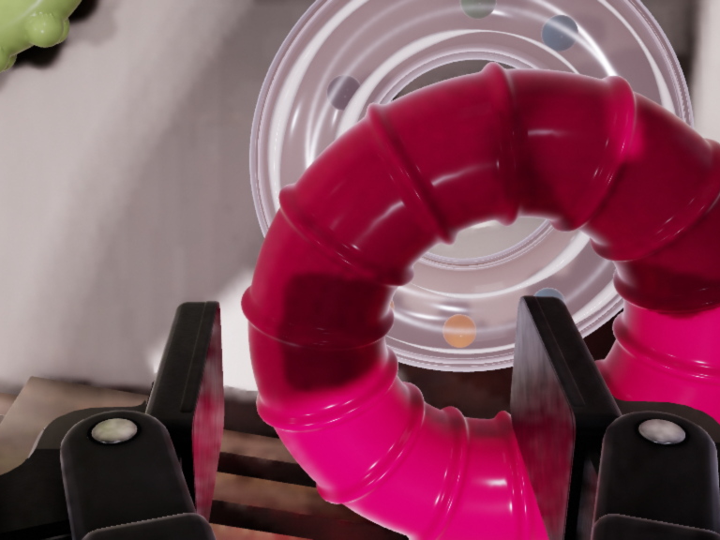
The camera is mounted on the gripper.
the spot at column 636, row 192/the spot at column 532, row 223 farther from lens: the spot at column 532, row 223
more distant of the red ring near column 648, row 201 / the spot at column 219, row 468: the spot at column 219, row 468
the spot at column 156, row 538 camera range: 4 in
the spot at column 582, row 464 distance from viewpoint: 5 in
the spot at column 219, row 468–the red ring near column 648, row 201 distance: 4 in
viewer distance to the spot at column 384, row 370: 7 in
estimated 3D distance, the spot at column 636, row 192 to the spot at column 532, row 223: 2 in
camera range to the spot at column 471, row 189: 7 in
